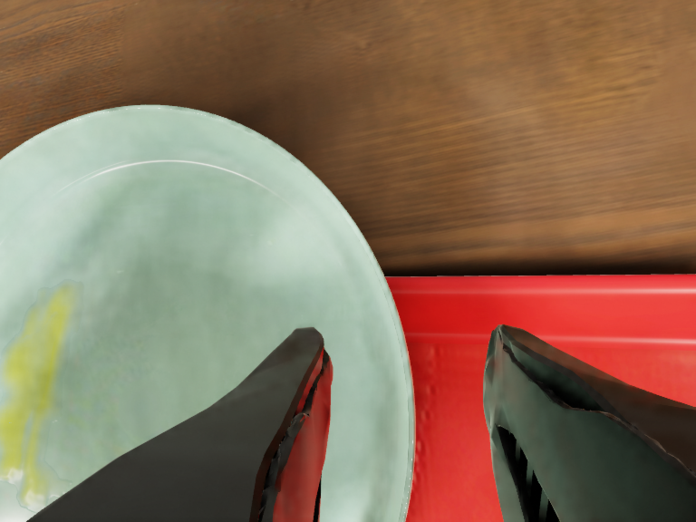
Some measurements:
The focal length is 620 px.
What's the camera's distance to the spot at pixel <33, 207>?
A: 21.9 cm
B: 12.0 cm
A
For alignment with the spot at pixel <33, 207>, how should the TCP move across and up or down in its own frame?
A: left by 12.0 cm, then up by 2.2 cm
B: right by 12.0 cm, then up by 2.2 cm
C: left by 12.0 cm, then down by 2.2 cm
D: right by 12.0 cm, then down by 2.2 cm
C
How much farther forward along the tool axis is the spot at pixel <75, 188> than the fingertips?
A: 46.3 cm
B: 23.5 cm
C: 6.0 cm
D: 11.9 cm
D
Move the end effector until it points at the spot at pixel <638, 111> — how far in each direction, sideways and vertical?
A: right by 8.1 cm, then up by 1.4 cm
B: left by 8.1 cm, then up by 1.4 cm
A
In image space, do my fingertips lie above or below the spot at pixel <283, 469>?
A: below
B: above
B
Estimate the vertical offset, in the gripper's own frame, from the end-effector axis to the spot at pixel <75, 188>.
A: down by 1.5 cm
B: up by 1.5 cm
A
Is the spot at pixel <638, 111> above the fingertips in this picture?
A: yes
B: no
A
